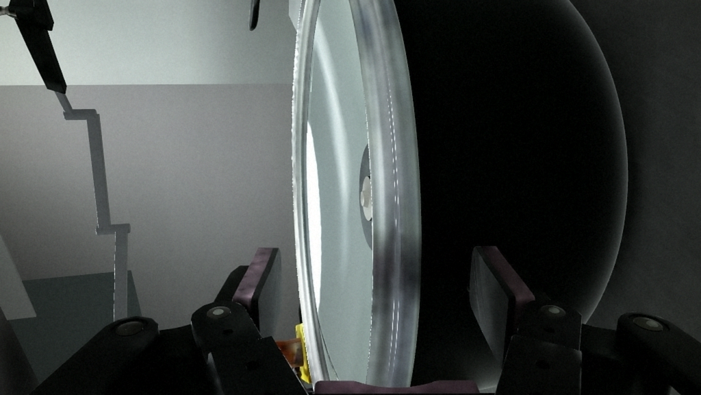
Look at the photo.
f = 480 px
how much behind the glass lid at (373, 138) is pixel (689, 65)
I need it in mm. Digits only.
33
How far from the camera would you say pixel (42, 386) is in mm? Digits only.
84
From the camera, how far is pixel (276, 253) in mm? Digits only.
144
